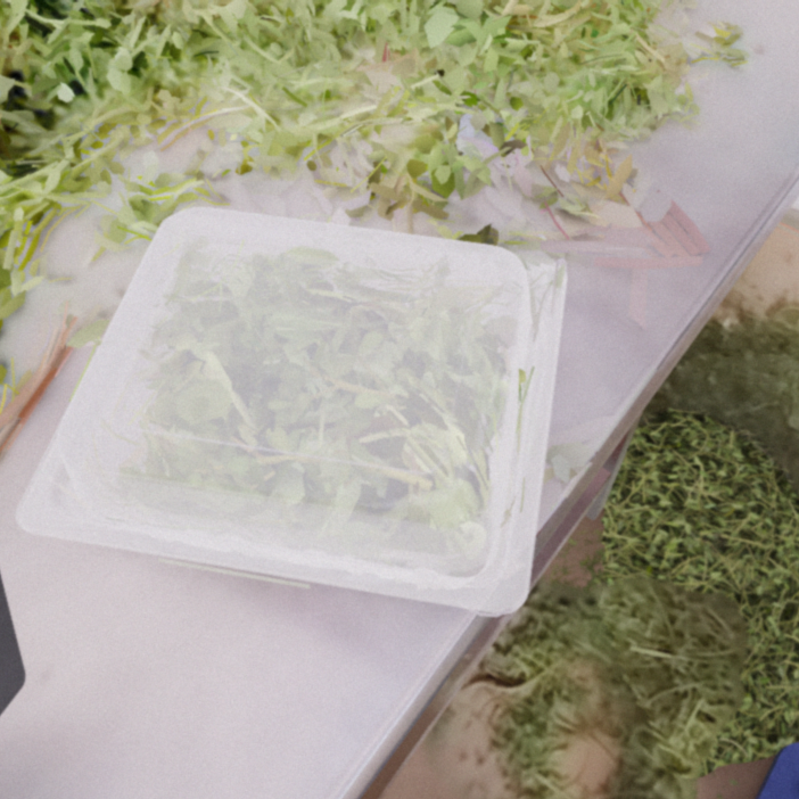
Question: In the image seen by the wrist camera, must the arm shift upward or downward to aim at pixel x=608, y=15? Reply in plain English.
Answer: Should be up.

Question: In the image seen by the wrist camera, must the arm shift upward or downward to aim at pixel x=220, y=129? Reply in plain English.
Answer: Should be up.

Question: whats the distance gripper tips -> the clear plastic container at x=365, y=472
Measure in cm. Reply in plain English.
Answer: approx 11.2 centimetres

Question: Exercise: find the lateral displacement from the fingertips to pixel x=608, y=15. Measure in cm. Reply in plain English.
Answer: That's 7.8 centimetres right.

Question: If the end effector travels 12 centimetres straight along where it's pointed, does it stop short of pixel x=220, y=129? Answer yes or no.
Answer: Yes.

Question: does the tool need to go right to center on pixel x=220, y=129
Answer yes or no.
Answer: No.

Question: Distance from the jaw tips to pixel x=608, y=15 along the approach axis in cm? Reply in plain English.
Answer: Approx. 34.8 centimetres.

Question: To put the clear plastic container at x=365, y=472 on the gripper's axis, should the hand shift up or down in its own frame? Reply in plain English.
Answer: Move down.

